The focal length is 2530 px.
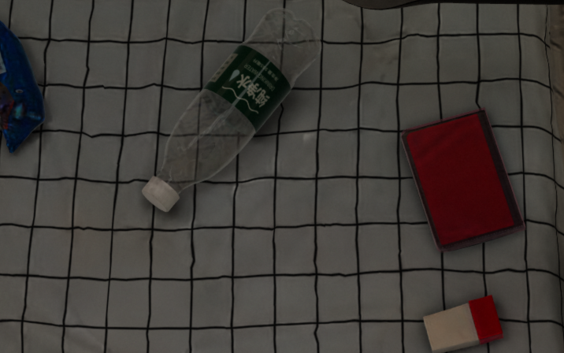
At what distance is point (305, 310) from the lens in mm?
2271

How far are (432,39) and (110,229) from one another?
1.147ft

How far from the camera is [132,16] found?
2.393 metres

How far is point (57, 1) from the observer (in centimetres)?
240.3

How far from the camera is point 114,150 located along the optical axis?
2341 millimetres

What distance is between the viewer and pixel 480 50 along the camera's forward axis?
2.357m

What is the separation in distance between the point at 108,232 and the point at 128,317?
8.5cm

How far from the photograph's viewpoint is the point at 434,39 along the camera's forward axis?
2364 mm

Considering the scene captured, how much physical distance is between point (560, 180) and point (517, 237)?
0.286ft

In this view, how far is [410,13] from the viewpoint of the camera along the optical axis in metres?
2.377

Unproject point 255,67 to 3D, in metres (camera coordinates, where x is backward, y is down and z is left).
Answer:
(-2.293, -0.099, 0.024)

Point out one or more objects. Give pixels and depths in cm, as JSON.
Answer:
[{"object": "red flat box", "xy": [447, 160], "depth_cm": 230.5}, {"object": "blue snack bag", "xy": [1, 61], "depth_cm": 233.8}, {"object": "clear plastic bottle", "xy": [253, 87], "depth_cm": 228.9}]

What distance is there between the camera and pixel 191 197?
2318 mm

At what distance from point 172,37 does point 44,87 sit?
0.128 m

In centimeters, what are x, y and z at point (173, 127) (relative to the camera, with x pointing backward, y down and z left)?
(-234.8, -4.6, 10.0)
